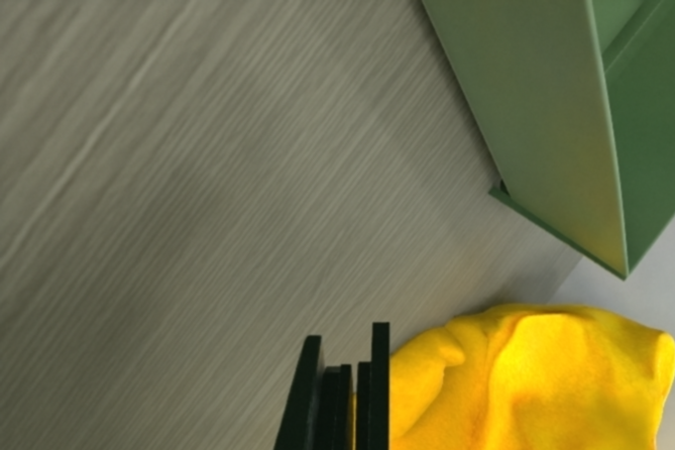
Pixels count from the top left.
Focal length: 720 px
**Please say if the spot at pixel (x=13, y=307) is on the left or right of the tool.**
From what I can see, left.

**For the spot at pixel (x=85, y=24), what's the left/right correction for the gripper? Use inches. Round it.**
Something like 2 inches left.

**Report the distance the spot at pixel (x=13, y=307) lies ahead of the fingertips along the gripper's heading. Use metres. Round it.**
Looks like 0.03 metres.

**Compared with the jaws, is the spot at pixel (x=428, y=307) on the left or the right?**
For the spot at pixel (x=428, y=307), it's right.

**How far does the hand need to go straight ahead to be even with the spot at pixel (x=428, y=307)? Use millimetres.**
157 millimetres ahead.

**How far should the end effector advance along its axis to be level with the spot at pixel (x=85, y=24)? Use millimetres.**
43 millimetres or so.

